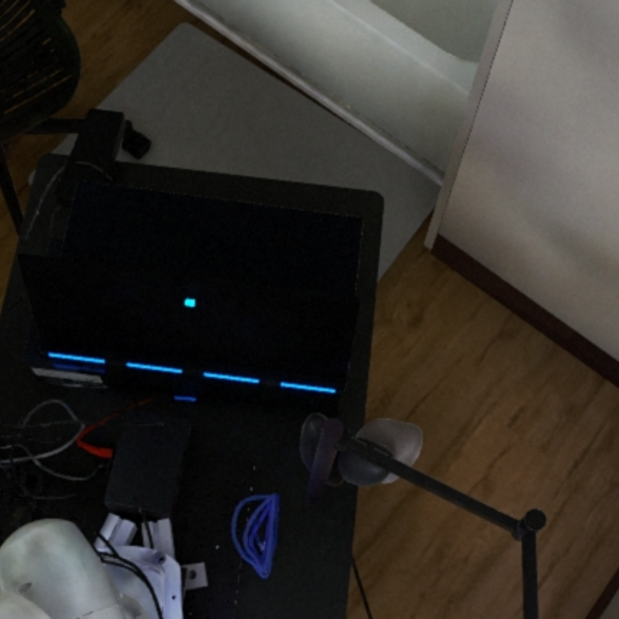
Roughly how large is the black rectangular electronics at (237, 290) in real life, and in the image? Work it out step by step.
True size ≈ 45.3 cm
Opposite edges: (17, 262), (359, 306)
Size in the image = √((359 - 17)² + (306 - 262)²) = 345 px
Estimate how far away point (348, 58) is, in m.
2.527
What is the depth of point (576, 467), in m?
2.409
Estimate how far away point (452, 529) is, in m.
2.336
